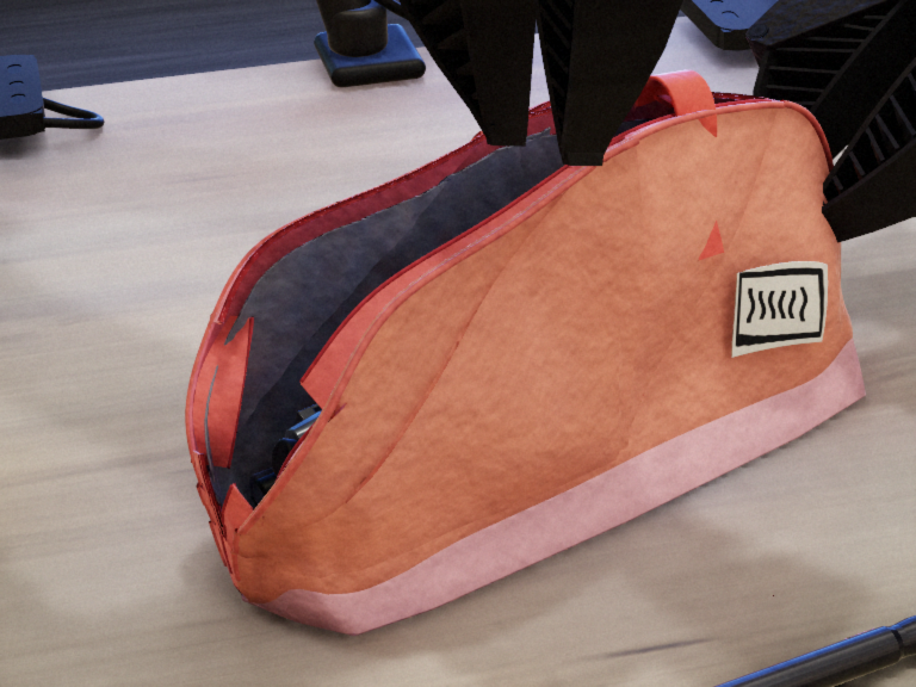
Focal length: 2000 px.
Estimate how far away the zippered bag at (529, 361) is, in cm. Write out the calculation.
Real size ≈ 12.0 cm
Edges: (435, 158), (608, 530)
Size in pixels = √((608 − 435)² + (530 − 158)²) = 410 px
Distance = focal length × real size ÷ size in pixels = 2000 × 12.0 ÷ 410 = 58.5 cm
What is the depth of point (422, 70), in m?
0.885
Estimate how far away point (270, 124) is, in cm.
85.1
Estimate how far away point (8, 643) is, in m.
0.551
